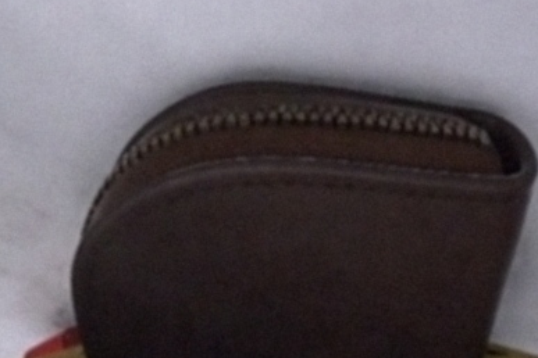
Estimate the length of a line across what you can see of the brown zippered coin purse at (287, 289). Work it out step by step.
True size: about 8.1 cm
Edges: (73, 255), (494, 323)
Size in the image = sqrt((494 - 73)^2 + (323 - 255)^2) = 426 px
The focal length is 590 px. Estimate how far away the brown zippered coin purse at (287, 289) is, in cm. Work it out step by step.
Distance = focal length * true size / size in the image = 590 * 8.1 / 426 = 11.2 cm
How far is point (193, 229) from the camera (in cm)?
9.9
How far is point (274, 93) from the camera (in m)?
0.11
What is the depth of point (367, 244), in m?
0.10
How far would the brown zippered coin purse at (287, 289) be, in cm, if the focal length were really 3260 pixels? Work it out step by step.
Distance = focal length * true size / size in the image = 3260 * 8.1 / 426 = 62.0 cm
